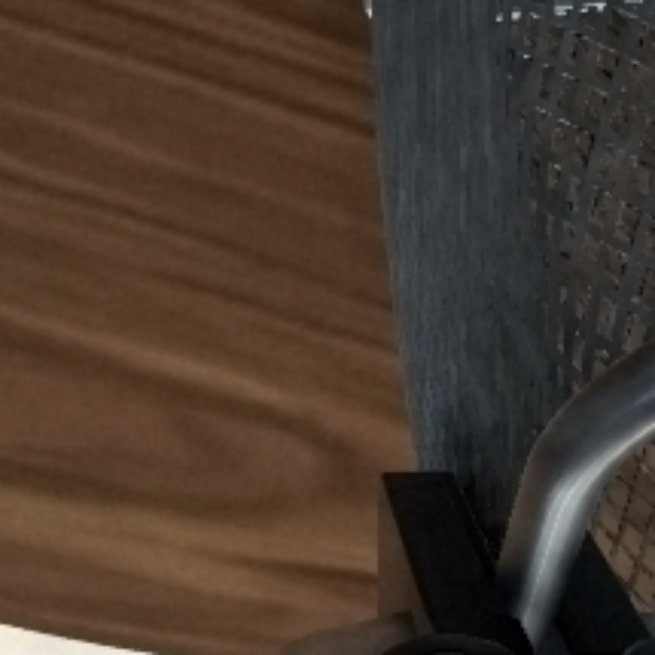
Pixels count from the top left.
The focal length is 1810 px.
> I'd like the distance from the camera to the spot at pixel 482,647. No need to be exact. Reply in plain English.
Maybe 13 centimetres.
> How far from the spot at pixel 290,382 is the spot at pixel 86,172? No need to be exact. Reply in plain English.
Approximately 5 centimetres.
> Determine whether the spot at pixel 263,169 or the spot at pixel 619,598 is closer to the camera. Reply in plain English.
The spot at pixel 619,598 is closest.
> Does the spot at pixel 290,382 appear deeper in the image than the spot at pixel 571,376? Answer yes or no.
yes
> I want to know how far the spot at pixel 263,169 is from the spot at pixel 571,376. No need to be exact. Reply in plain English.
Roughly 15 centimetres in a straight line.
